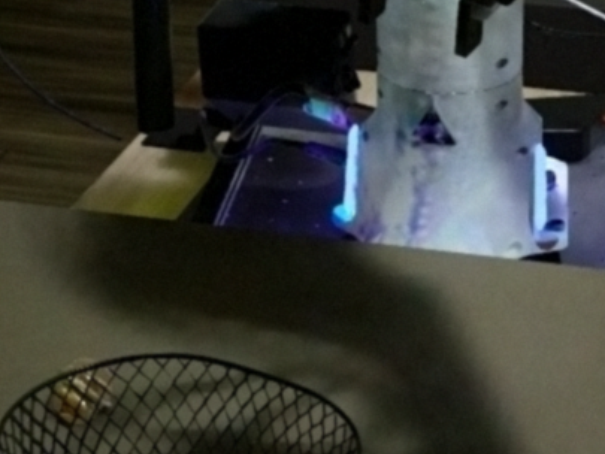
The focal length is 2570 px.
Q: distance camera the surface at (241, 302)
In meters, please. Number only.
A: 1.76
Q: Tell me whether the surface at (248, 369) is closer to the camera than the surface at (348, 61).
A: yes
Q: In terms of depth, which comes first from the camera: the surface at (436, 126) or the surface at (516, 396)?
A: surface at (516, 396)
